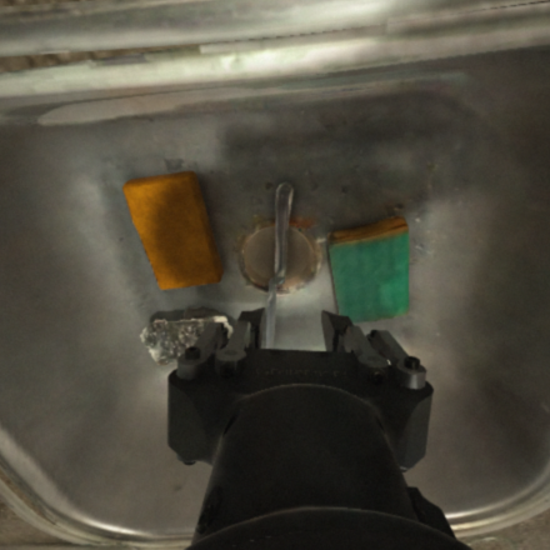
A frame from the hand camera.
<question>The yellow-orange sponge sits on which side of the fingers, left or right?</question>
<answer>Left.</answer>
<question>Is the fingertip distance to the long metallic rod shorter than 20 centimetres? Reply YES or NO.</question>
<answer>YES.</answer>
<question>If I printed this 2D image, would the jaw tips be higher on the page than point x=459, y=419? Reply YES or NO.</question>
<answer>YES.</answer>
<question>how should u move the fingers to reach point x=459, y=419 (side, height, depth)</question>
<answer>Right: 16.9 centimetres, down: 14.0 centimetres, forward: 8.2 centimetres.</answer>
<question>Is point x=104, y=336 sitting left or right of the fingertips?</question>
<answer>Left.</answer>
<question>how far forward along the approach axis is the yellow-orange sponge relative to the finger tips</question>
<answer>7.6 centimetres.</answer>
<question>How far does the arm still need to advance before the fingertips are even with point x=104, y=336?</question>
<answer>10.6 centimetres.</answer>
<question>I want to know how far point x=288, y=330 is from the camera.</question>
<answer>39.0 centimetres.</answer>
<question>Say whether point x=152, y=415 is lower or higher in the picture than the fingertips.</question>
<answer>Lower.</answer>
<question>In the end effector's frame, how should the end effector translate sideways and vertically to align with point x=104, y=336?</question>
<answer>Left: 19.0 centimetres, down: 5.9 centimetres.</answer>
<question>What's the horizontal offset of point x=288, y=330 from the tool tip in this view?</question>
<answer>Left: 0.3 centimetres.</answer>
